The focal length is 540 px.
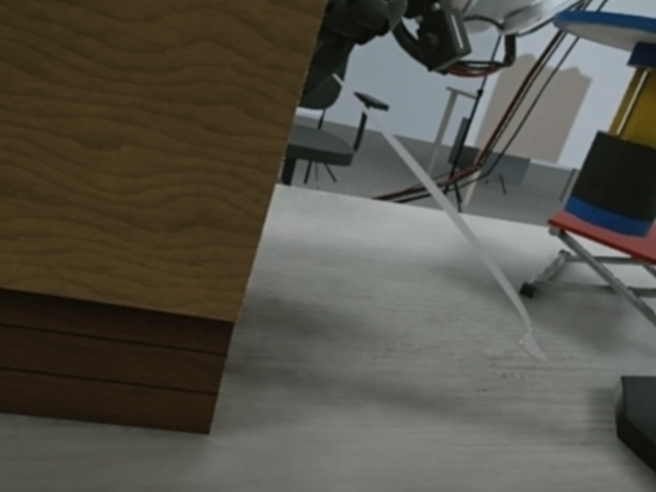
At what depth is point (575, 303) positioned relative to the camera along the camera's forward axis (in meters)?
0.53

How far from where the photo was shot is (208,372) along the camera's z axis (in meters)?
0.23

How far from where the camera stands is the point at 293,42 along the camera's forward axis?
15.0 centimetres

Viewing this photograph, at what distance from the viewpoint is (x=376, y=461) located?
0.26 m

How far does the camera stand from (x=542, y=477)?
0.942 feet

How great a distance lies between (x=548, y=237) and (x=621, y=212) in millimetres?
448

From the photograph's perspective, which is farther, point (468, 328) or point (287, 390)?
point (468, 328)

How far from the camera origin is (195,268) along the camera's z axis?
0.649ft

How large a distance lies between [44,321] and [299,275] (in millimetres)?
235

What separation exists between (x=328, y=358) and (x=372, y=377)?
29 mm

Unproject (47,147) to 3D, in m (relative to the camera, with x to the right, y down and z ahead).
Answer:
(-0.087, -0.030, 0.162)

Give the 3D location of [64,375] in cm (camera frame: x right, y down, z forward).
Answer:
(-11.1, 5.4, 22.3)

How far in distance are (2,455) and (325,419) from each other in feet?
0.48

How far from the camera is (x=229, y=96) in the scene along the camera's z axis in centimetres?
15.8

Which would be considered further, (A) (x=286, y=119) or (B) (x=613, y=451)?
(B) (x=613, y=451)

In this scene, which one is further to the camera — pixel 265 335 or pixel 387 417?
pixel 265 335

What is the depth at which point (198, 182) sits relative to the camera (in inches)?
6.89

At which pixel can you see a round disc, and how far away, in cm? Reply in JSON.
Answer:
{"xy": [611, 31], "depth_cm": 29.0}
